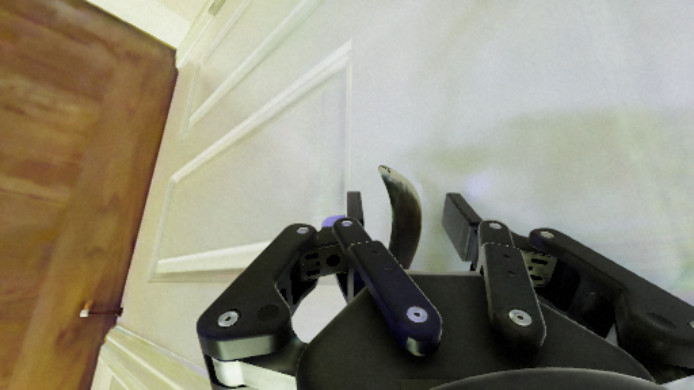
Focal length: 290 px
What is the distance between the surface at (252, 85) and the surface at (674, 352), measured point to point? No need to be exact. Estimated: 51 cm.
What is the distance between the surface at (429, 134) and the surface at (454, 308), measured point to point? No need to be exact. Estimated: 15 cm.
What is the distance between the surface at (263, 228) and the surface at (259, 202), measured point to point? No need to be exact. Estimated: 4 cm.
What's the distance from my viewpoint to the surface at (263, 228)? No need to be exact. Looks like 34 cm.
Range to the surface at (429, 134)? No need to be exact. Approximately 21 cm.
